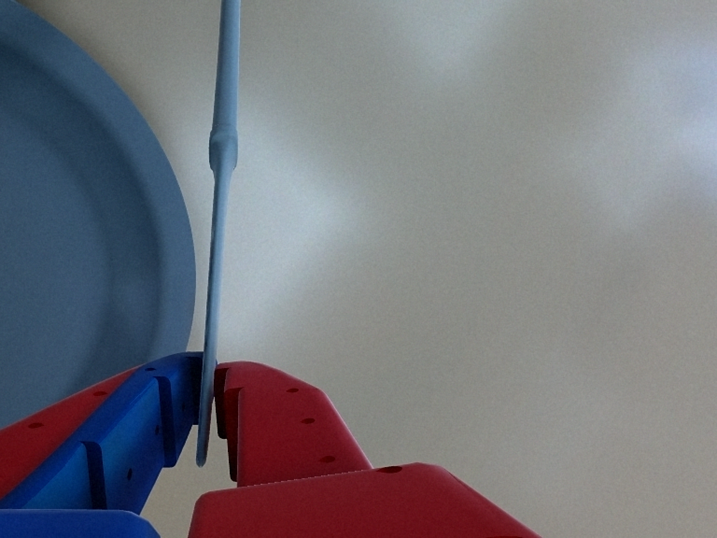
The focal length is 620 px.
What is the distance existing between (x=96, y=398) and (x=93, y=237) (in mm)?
126

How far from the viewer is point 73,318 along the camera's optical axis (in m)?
0.194

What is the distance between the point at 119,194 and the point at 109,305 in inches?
1.42

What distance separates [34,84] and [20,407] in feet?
0.316

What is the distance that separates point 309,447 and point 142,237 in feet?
0.474

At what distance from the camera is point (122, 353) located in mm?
200

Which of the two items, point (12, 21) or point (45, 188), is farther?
point (45, 188)

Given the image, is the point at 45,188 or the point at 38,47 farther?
the point at 45,188

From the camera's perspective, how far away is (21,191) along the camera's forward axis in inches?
7.05

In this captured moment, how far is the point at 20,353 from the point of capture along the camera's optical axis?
0.188 meters

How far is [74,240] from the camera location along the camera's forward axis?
19.0 cm

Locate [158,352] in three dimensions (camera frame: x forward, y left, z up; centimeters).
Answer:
(19.8, 6.3, -2.6)

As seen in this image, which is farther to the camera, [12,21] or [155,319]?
[155,319]

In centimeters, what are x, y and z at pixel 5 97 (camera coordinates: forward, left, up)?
(17.0, 9.6, 4.7)

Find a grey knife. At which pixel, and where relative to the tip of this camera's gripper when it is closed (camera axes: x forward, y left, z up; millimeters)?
(231,33), offset (17, 17, 64)

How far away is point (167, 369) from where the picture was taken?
9.0cm

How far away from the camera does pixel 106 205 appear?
0.625ft

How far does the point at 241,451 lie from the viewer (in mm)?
67
